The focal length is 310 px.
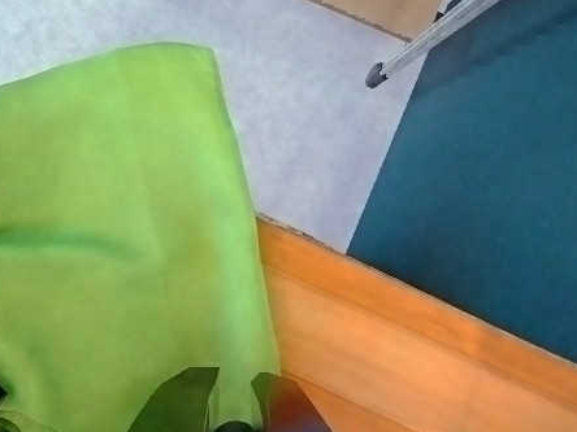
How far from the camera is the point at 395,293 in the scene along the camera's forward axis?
0.13 metres

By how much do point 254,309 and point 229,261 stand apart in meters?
0.02

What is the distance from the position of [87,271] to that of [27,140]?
54 millimetres

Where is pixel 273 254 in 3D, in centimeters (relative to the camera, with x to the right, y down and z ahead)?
(-0.8, 1.3, 12.4)

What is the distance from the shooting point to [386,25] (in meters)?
0.49

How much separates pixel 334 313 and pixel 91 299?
0.288ft

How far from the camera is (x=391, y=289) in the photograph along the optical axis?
0.439 feet

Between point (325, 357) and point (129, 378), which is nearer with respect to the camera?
point (129, 378)

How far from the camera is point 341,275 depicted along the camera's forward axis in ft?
0.42

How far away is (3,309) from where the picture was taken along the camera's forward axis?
9.4cm

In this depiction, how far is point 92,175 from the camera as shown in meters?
0.10

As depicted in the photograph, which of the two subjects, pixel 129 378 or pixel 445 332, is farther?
pixel 445 332

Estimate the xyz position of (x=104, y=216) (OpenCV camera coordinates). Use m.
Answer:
(-0.066, -0.001, 0.101)

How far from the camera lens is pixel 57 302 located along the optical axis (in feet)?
0.32

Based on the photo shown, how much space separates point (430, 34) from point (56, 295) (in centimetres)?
53.4

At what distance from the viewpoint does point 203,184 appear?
0.345 ft

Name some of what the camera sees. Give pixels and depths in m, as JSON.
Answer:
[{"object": "green cloth", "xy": [116, 210], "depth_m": 0.100}]

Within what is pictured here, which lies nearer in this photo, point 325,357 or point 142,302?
point 142,302
